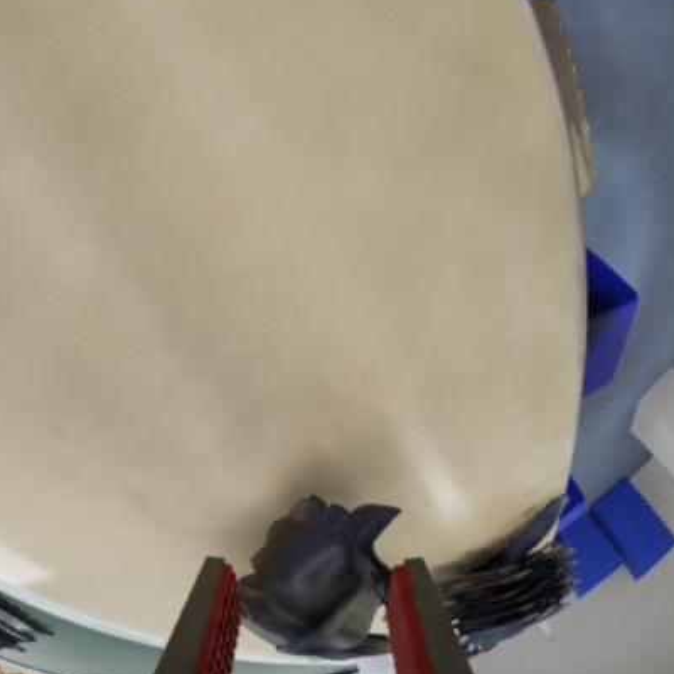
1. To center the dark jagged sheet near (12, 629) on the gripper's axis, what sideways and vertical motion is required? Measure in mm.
Left 261 mm / down 202 mm
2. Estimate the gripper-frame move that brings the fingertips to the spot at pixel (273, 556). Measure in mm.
Left 14 mm / down 16 mm / forward 29 mm
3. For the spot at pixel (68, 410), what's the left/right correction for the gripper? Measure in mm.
Left 71 mm
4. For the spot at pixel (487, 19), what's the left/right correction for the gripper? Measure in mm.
Right 43 mm
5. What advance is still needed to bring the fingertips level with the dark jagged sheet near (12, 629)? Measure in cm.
4.6 cm
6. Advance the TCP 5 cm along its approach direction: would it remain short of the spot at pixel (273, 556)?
No
